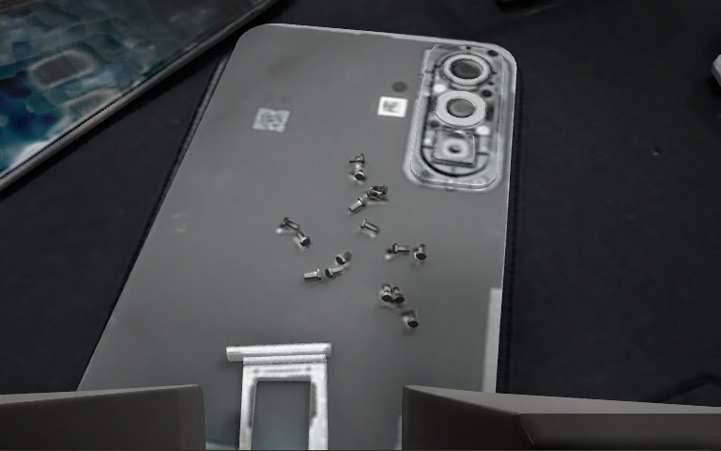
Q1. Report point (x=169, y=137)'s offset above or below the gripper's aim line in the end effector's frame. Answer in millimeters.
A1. up by 37

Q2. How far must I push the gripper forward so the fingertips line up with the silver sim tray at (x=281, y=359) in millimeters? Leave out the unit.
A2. 24

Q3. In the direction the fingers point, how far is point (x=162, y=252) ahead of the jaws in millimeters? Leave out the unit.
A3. 46

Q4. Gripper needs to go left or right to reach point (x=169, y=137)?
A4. left

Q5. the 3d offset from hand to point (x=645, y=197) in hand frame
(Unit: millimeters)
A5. right by 72, up by 24, forward by 64

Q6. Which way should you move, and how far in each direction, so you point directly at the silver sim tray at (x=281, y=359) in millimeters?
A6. left by 6, up by 2

